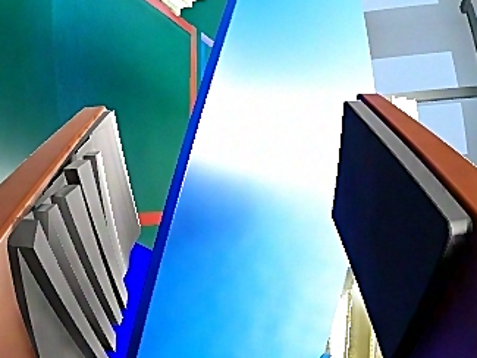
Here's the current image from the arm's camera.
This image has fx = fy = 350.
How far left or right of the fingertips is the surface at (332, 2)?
4.9 cm right
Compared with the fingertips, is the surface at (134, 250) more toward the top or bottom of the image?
Bottom
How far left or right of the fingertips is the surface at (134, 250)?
3.7 cm left
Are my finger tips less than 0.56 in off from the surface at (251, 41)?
Nope
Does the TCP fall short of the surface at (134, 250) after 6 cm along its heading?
Nope
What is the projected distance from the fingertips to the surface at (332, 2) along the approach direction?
11.0 cm
